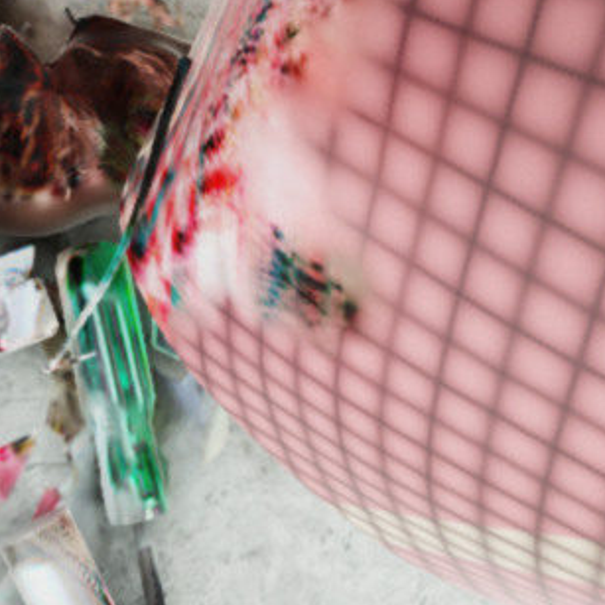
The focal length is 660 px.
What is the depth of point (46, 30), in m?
0.268
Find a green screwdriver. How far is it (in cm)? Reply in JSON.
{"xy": [103, 389], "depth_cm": 22.9}
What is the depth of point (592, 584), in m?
0.107
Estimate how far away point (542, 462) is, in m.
0.093
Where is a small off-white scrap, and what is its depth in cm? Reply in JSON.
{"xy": [26, 312], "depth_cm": 22.9}
